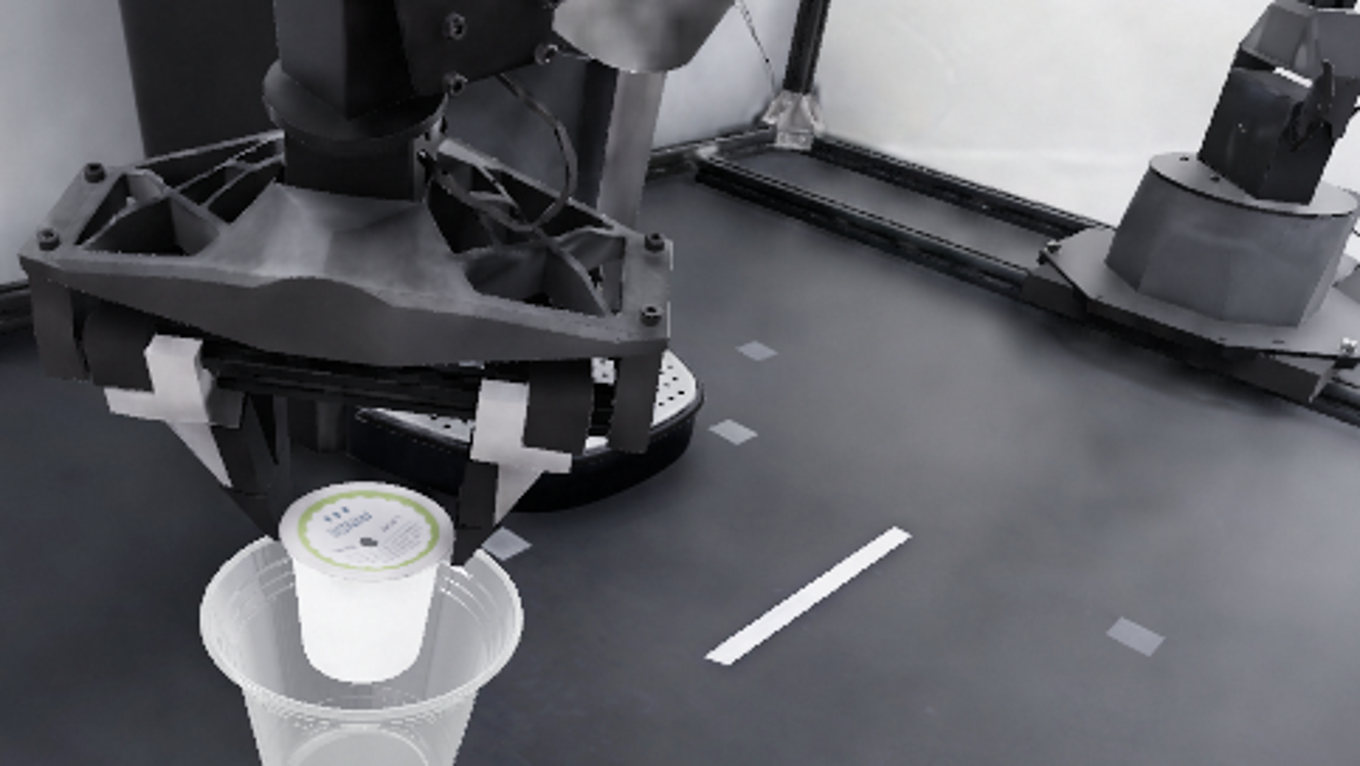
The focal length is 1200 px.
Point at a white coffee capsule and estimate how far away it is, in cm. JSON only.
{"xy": [389, 530], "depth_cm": 35.4}
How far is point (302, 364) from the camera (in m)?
0.287
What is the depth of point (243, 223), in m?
0.259
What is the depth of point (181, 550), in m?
0.496
